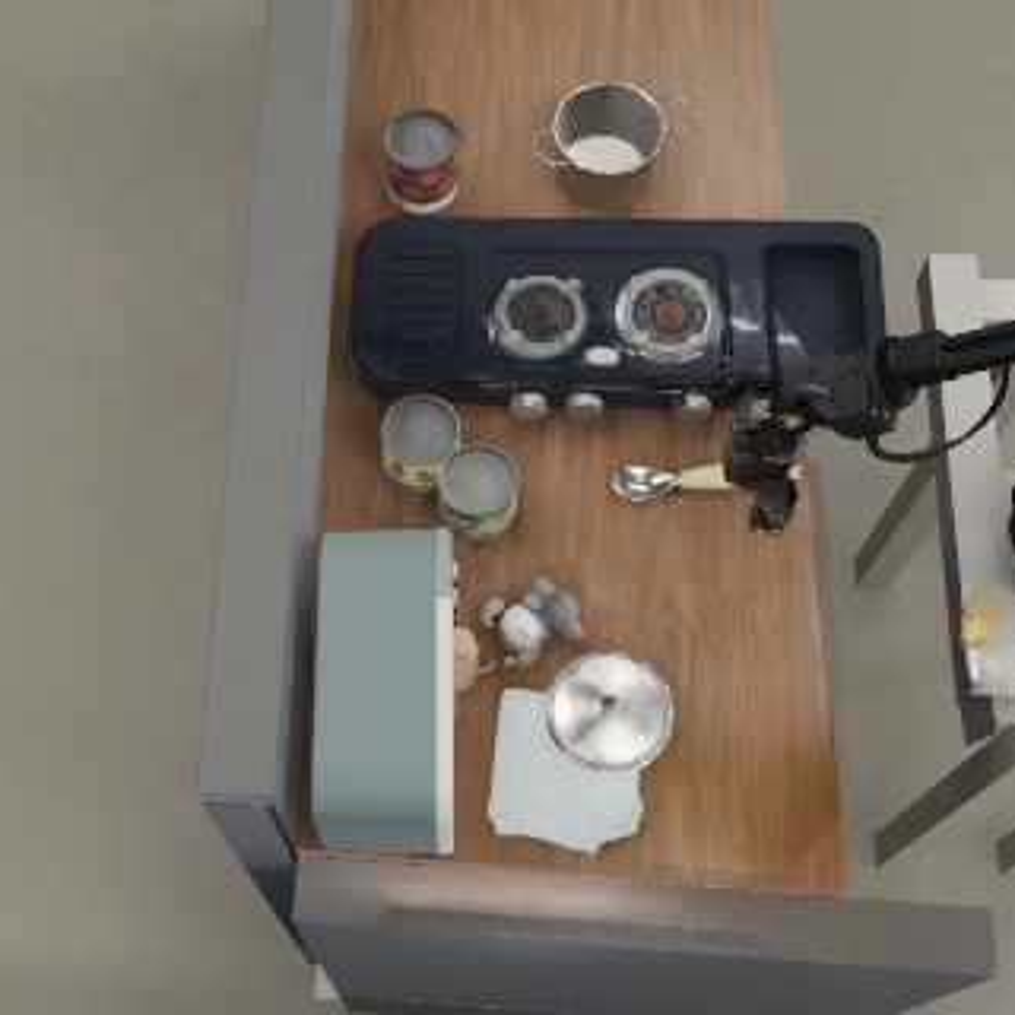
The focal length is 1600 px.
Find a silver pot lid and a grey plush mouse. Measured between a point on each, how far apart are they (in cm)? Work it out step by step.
Silver pot lid: at (594, 712), depth ≈ 122.5 cm
Grey plush mouse: at (556, 607), depth ≈ 124.5 cm
Difference across the image ≈ 8.3 cm
Depth difference = 124.5 - 122.5 = 2.0 cm
Straight-line distance = √(difference across the image² + depth difference²) = √(8.3² + 2.0²) = 8.5 cm
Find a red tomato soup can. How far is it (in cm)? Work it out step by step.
Location: (423, 201)
Opposite edges: (387, 183), (456, 183)
Size in the image = 456 - 387 = 69 px
Real size ≈ 6.0 cm
Distance from the camera = focal length · real size / size in the image = 1600 · 6.0 / 69 = 139.1 cm
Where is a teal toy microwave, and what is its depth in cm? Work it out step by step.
Location: (366, 705)
Opposite edges: (388, 852), (399, 530)
Size in the image = √((399 - 388)² + (852 - 530)²) = 322 px
Real size ≈ 23.1 cm
Distance from the camera = focal length · real size / size in the image = 1600 · 23.1 / 322 = 114.8 cm
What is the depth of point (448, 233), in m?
1.36
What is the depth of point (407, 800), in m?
1.08
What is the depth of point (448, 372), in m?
1.31
